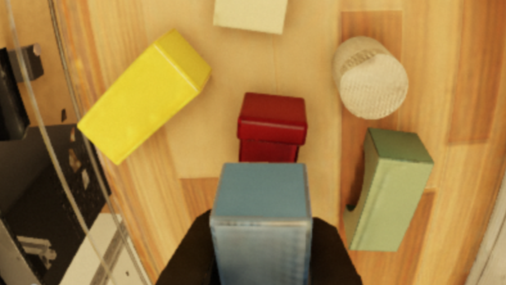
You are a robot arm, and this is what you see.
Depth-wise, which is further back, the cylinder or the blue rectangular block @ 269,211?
the cylinder

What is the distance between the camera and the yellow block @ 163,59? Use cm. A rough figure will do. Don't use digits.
fourteen centimetres

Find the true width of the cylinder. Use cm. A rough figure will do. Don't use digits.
three centimetres

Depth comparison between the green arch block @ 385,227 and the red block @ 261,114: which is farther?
the green arch block

